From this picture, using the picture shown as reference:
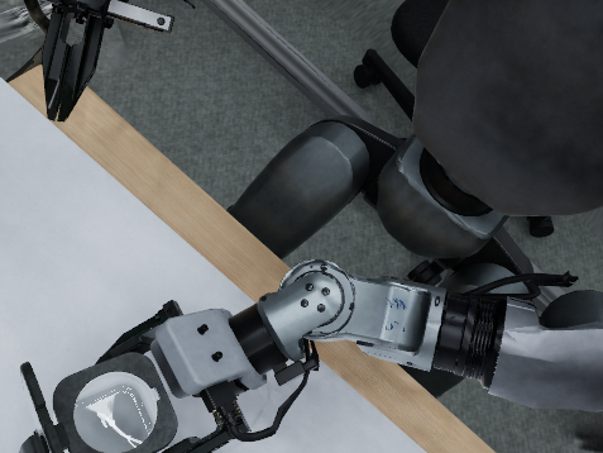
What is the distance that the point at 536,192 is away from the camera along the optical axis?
1.687 ft

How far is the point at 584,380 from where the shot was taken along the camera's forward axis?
1.364 ft

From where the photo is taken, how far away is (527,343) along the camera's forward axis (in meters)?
0.42

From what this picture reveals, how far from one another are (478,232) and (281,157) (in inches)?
8.79

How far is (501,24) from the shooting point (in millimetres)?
404

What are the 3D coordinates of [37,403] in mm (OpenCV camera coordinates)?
(-150, 100, 366)

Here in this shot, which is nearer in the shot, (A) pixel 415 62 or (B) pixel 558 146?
(B) pixel 558 146

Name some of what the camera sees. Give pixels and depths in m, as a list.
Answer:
- clear jar (119, 408): 0.529 m

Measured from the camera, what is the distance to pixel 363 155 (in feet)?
2.32

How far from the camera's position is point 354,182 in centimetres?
70.1

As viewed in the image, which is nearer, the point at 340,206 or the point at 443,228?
the point at 443,228

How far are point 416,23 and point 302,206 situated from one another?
2.076ft

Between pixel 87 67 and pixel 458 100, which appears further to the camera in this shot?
pixel 458 100

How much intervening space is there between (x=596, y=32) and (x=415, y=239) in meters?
0.35

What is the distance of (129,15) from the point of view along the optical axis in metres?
0.43

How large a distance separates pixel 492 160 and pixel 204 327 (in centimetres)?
26.3

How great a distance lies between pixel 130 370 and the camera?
0.47 m

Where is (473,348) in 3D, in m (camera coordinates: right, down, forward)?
(0.115, 0.081, 0.436)
